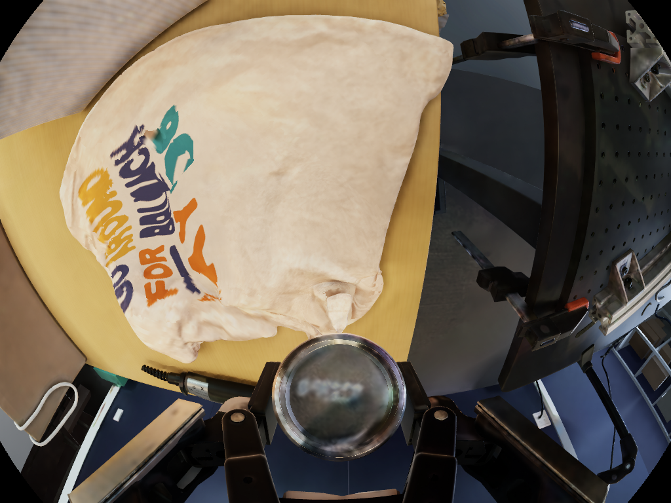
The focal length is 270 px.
Q: Check which of the steel cup at (357,412) and the white rope handle at (76,391) is farther from the camera. Use a full sentence.
A: Between the steel cup at (357,412) and the white rope handle at (76,391), the object deeper in the scene is the white rope handle.
Q: How far away does the spot at (65,215) sit from the point where this was shot (meters)? Use a full sentence.
A: In this image, the depth of the spot at (65,215) is roughly 0.210 m.
Q: Between the steel cup at (357,412) and the white rope handle at (76,391), how far is it (meters)? Use a full sentence.
A: The white rope handle at (76,391) and the steel cup at (357,412) sit about 0.692 m from each other.
Q: The spot at (416,364) — depth (meters)? Use a full sentence.
A: From where the picture was taken, the spot at (416,364) is about 1.558 m away.
Q: How far is it from the spot at (164,314) over to the spot at (310,268) (meters)? Use a full sentence.
A: The actual distance between the spot at (164,314) and the spot at (310,268) is close to 0.183 m.
Q: Which one is closer to the lens, the spot at (164,314) or the spot at (538,94), in this image? Use a full sentence.
A: Of the spot at (164,314) and the spot at (538,94), the camera is closer to the spot at (164,314).
